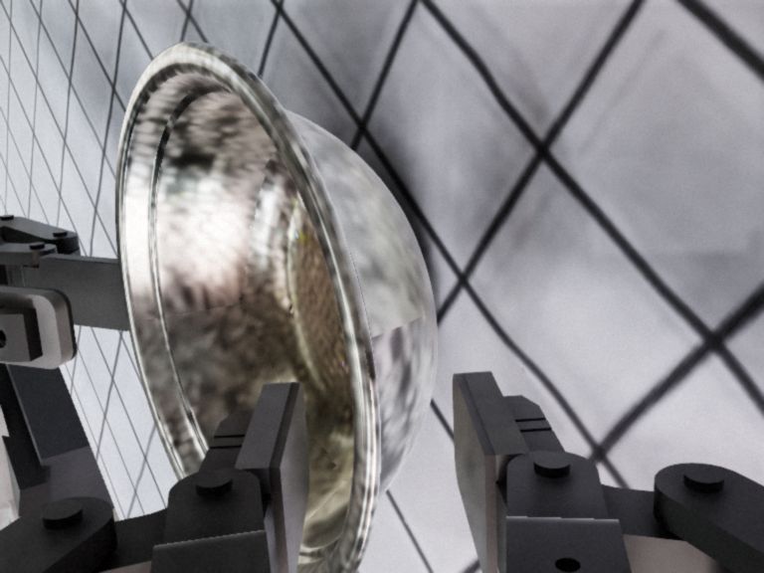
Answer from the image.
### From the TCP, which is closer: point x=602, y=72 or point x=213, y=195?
Point x=602, y=72.

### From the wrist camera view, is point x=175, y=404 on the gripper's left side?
Yes.

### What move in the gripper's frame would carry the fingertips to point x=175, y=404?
Left: 5.9 cm, down: 3.3 cm, forward: 9.7 cm.

